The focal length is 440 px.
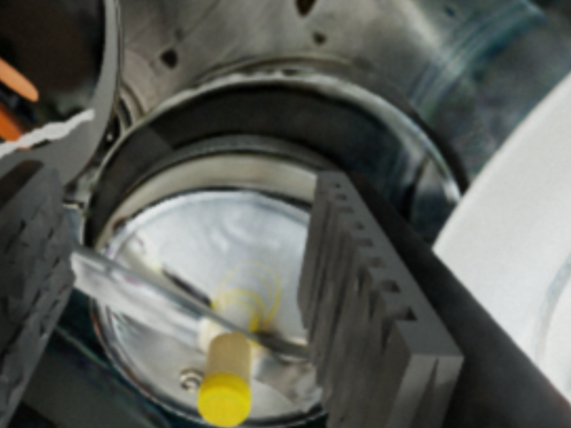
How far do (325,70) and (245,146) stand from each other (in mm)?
123

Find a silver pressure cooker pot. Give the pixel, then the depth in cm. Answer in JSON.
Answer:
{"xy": [264, 167], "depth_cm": 20.8}

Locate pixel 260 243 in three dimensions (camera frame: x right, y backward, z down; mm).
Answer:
(-13, -208, 14)

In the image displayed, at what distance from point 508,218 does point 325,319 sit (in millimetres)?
84

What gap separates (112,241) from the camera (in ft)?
0.699

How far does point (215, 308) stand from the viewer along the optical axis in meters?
0.210

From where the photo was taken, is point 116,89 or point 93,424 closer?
point 116,89

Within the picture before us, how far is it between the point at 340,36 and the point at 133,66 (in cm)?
14.1

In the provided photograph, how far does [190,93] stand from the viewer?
0.232 meters

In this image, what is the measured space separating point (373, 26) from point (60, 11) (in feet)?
0.631

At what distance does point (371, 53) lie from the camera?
31.3 cm

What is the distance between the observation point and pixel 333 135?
250 mm

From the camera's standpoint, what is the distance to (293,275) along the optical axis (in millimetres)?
212

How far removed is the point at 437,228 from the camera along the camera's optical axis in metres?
0.271

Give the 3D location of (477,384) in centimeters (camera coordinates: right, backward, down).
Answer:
(1.3, -3.4, 1.3)

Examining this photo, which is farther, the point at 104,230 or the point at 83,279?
the point at 104,230

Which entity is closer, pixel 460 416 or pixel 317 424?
pixel 460 416

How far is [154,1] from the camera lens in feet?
0.963
